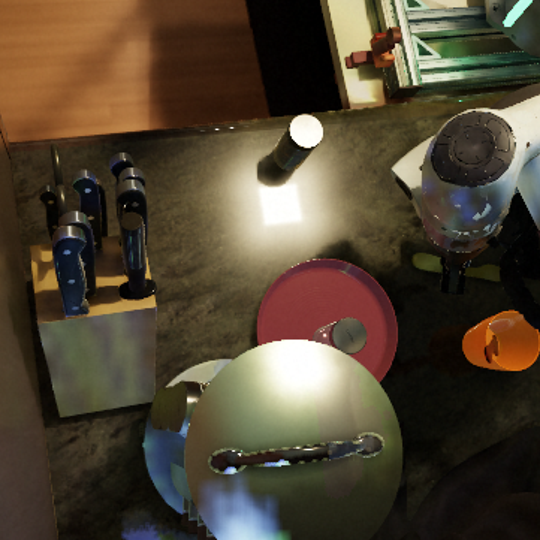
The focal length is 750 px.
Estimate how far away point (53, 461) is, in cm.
87.4
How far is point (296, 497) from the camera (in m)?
0.582
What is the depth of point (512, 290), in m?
0.771
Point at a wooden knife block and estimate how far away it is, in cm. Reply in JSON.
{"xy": [93, 380], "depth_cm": 80.7}
